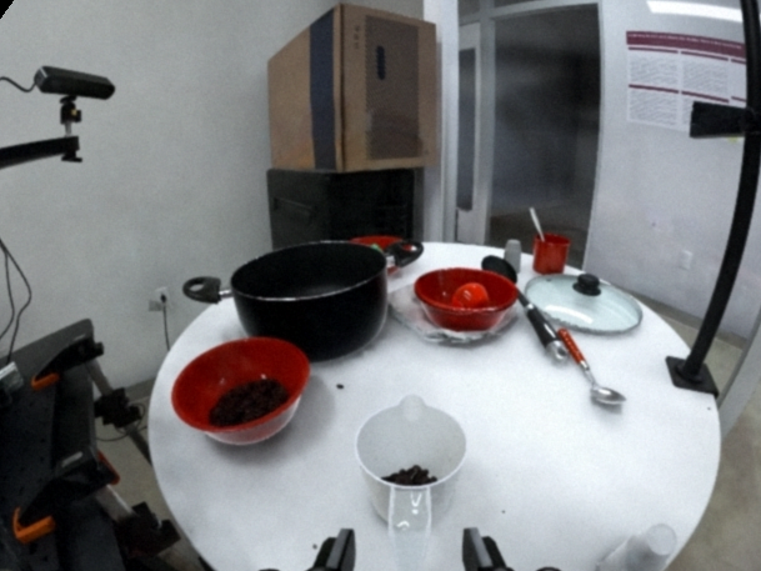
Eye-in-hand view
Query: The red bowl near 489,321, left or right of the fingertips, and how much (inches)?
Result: 5 right
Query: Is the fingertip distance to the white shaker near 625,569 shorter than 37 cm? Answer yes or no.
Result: Yes
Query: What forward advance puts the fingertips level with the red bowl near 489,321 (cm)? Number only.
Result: 32
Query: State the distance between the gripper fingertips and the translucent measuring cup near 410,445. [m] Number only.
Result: 0.14
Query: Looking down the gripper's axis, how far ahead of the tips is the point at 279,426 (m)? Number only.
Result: 0.17
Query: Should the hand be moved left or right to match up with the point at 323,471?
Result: left
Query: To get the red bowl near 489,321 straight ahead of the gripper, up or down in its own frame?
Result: up
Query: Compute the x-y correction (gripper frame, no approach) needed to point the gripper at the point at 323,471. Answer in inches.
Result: 3 left, 1 down
